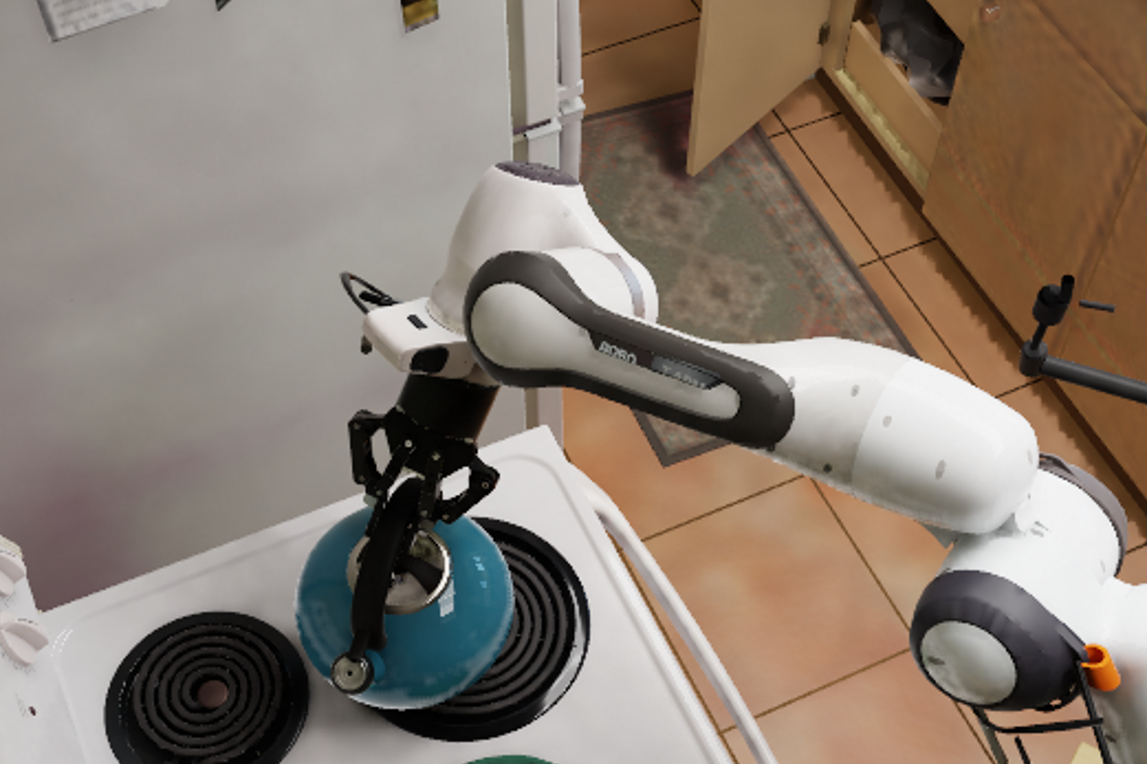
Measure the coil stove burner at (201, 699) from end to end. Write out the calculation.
Physical size ≈ 13.7 cm
Opposite edges: (156, 745), (260, 640)
Size in the image = √((260 − 156)² + (745 − 640)²) = 148 px
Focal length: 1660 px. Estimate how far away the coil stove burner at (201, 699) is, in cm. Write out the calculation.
Depth = focal length × physical size ÷ size in the image = 1660 × 13.7 ÷ 148 = 153.7 cm
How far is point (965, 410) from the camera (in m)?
1.146
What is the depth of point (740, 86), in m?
2.993
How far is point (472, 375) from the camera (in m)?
1.339
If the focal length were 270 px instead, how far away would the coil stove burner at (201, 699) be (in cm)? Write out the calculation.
Depth = focal length × physical size ÷ size in the image = 270 × 13.7 ÷ 148 = 25.0 cm
